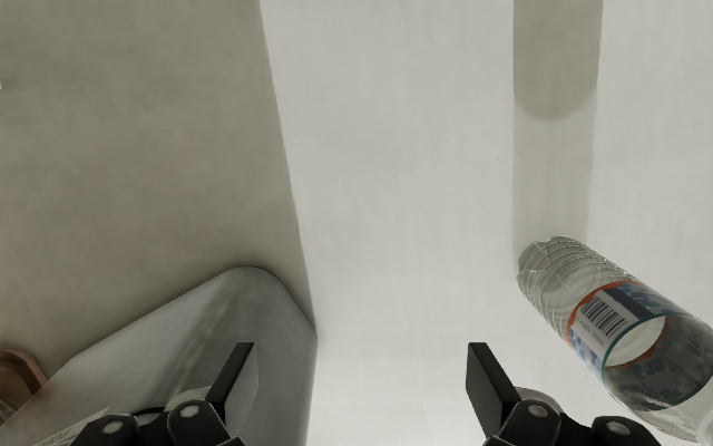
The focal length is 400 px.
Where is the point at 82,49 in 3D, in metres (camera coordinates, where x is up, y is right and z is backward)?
(0.128, -0.203, -0.297)

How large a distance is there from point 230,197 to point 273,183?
3.9 cm

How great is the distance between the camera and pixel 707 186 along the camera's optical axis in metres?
0.34

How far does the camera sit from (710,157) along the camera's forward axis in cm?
33.3

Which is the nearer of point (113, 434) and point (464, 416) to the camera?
point (113, 434)

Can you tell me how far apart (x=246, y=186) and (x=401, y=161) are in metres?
0.13

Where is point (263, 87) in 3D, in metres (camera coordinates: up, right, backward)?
(0.104, -0.072, -0.308)

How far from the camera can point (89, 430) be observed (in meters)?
0.10

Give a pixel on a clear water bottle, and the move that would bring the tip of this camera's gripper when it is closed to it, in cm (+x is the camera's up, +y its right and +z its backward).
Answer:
[591, 311], offset (-0.3, 14.5, -8.2)

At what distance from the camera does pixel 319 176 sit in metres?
0.33

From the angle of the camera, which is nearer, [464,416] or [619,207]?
[619,207]

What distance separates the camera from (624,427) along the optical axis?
0.346 ft

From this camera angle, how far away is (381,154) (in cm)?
32.6

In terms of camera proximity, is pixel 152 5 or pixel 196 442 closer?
pixel 196 442

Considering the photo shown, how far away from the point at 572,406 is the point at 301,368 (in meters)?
0.29

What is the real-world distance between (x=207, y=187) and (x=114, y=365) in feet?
0.48

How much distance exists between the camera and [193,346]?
0.24m

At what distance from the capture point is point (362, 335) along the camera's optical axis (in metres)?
0.38
